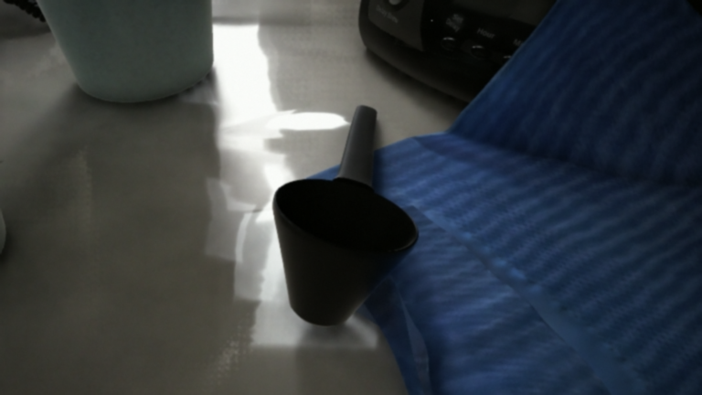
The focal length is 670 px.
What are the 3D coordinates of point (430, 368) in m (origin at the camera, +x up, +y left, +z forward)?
(-0.040, -0.018, 0.155)

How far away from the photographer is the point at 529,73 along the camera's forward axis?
218 millimetres

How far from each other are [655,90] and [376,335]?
0.12m

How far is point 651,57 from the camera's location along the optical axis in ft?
0.67

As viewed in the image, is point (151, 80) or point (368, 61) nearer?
point (151, 80)

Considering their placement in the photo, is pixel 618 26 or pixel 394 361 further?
pixel 618 26

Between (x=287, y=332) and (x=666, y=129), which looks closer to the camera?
(x=287, y=332)

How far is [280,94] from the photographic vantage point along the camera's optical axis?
10.26 inches

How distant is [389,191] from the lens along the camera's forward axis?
20.9 cm

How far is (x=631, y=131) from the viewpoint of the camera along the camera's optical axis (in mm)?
207

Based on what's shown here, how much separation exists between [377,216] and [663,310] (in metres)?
0.07

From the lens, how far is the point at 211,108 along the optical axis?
10.02 inches

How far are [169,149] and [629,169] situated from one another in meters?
0.15

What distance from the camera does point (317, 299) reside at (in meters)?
0.15

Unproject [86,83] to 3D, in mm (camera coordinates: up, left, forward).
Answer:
(44, 102, 257)

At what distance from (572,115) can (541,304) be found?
7.1 centimetres

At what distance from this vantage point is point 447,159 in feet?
0.72
